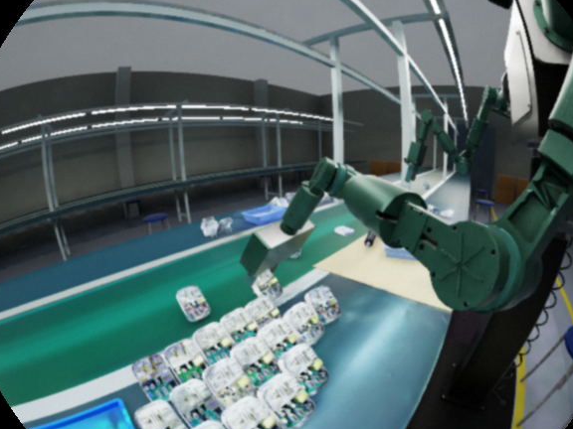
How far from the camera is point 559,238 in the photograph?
0.810 ft

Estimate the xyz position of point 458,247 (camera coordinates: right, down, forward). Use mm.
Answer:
(119, 23, 132)

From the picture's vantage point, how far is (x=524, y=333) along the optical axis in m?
0.309

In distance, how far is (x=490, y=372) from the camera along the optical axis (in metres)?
0.372

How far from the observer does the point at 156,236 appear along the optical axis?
1.036 metres

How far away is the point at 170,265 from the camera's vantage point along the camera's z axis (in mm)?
757

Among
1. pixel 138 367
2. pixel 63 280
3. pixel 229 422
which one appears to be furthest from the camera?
pixel 63 280

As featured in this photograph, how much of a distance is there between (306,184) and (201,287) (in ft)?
1.471

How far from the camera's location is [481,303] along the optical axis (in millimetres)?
105

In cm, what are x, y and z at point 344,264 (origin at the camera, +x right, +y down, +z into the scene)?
(18.4, 15.9, 71.8)

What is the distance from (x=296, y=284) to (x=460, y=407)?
707 mm

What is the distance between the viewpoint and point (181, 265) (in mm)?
759

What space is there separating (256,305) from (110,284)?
555 mm

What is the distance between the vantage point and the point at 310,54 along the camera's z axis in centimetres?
111.8

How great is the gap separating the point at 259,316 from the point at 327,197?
1.249 meters

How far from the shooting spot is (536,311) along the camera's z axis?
28.9 cm

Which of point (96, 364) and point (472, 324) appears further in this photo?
point (472, 324)

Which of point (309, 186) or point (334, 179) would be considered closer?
point (334, 179)

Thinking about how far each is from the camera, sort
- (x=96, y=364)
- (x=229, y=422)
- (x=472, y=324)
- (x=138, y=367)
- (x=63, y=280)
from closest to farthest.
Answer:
(x=229, y=422)
(x=138, y=367)
(x=96, y=364)
(x=63, y=280)
(x=472, y=324)

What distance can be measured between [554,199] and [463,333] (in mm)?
1630

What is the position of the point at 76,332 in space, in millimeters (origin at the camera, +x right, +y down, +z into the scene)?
(-540, 293, 374)

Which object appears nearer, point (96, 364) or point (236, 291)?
point (96, 364)

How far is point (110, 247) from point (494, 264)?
4.134 ft
